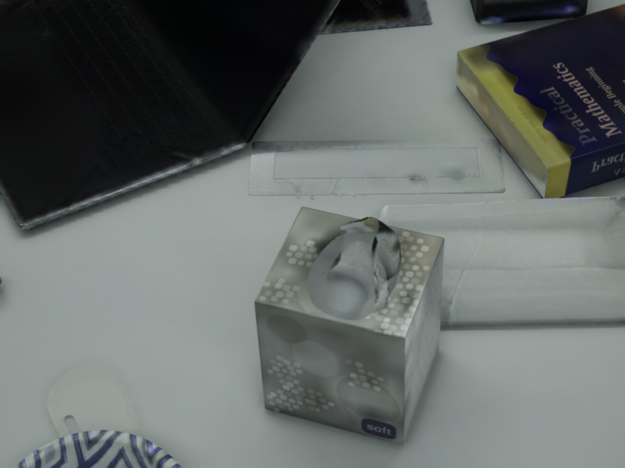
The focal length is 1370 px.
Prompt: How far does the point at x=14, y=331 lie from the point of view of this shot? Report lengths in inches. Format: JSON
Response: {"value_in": 46.1}

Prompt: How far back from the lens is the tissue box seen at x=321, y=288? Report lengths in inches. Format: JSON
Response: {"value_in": 40.0}

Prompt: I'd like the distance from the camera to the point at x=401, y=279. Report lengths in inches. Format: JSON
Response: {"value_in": 40.1}

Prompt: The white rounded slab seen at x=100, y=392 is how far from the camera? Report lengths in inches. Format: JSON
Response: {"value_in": 44.0}

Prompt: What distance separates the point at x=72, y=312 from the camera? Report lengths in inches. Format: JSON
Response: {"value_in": 46.6}

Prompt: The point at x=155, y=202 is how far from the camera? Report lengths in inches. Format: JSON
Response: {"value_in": 50.2}

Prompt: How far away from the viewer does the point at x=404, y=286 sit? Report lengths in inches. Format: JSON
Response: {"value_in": 39.9}

